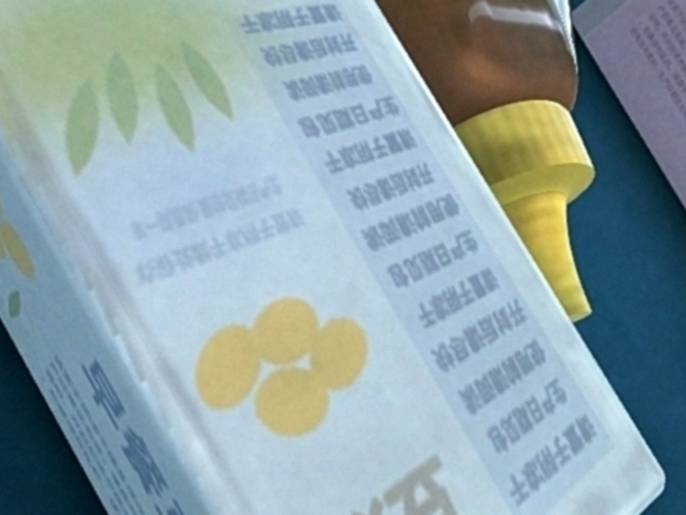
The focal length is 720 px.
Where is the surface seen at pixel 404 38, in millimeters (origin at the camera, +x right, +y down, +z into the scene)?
(12, -44, 144)

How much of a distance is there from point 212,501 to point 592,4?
8.08 inches

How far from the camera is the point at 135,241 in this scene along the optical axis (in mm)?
84

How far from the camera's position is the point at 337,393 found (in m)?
0.09

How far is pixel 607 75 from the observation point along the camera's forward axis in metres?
0.23

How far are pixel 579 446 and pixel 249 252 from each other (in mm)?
56

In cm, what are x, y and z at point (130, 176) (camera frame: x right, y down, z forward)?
(-2.6, -1.0, 8.7)

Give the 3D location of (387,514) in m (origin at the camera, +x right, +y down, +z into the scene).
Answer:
(0.005, 0.030, 0.086)

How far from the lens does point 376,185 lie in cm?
10.7

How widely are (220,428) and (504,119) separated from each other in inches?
3.30

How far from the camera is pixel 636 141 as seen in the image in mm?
225

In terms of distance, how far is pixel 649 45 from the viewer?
0.710 feet

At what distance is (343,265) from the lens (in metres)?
0.10

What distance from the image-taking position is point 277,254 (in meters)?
0.09

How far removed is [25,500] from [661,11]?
8.10 inches

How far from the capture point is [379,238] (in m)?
0.10

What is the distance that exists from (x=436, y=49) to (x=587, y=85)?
0.342ft

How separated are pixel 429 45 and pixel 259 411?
86 millimetres
